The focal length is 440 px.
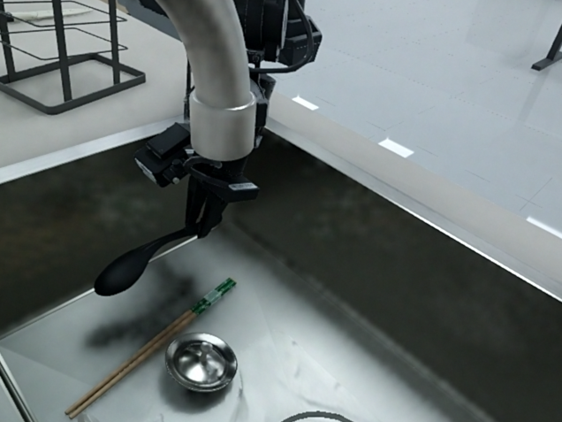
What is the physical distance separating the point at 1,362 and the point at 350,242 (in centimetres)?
40.7

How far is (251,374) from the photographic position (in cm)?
49.9

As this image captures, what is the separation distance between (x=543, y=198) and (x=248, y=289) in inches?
73.34

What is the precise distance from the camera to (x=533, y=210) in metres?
1.898

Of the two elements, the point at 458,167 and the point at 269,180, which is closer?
the point at 269,180

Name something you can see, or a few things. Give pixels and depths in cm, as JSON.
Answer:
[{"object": "dark grey rack", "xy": [64, 79], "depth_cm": 52.5}, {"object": "black spoon", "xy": [117, 278], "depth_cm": 47.1}, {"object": "wooden chopsticks", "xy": [163, 340], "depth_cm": 51.2}]

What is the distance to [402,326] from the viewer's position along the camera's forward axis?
520 mm

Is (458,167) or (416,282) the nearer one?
(416,282)

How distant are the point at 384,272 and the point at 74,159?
361mm

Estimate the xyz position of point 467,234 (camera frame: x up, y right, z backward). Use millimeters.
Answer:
(-23, 182, -426)

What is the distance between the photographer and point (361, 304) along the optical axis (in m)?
0.558

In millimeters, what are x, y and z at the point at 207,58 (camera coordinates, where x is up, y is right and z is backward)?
(45, -22, -131)

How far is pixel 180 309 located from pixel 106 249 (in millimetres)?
120

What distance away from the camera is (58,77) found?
616 millimetres

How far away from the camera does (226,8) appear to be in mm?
121

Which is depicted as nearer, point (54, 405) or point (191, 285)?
point (54, 405)

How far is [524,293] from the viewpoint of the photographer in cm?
39.0

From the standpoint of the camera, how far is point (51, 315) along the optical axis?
0.531 m
